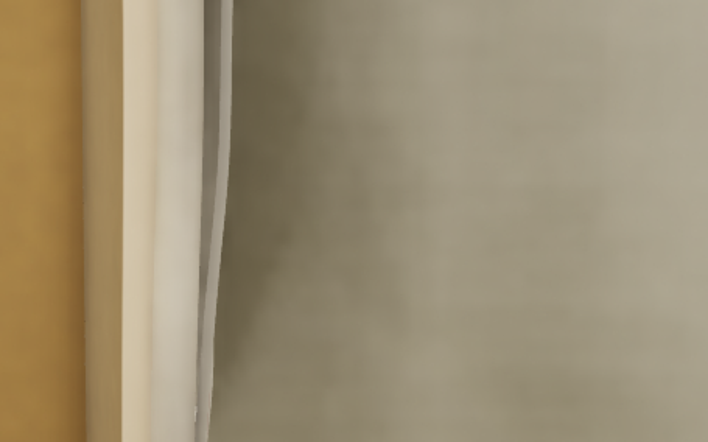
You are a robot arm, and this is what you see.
[request] If I drew a straight line from the surface at <486, 63> to the surface at <31, 291>, how long would it be?
[reply] approx. 19.1cm
[request] Not the pixel distance, the real one: how far is the surface at <271, 108> from the surface at <189, 106>?
[reply] approx. 20.9cm
[request] From the camera, how far is the surface at <486, 63>?
[reply] approx. 30.0cm
[request] What's the camera depth reading for the surface at <271, 108>?
[reply] approx. 29.8cm
[request] Which is closer: the surface at <189, 106>, the surface at <556, 165>?
[reply] the surface at <189, 106>
[request] Say whether the surface at <31, 291> sits closer to the lens than the surface at <699, 335> does.
[reply] yes
[request] Work out how far the surface at <417, 304> is from the camera's viewpoint.
[reply] approx. 30.7cm
[request] Let me check the distance from the surface at <556, 165> to the surface at <417, 304>.
[reply] approx. 3.7cm
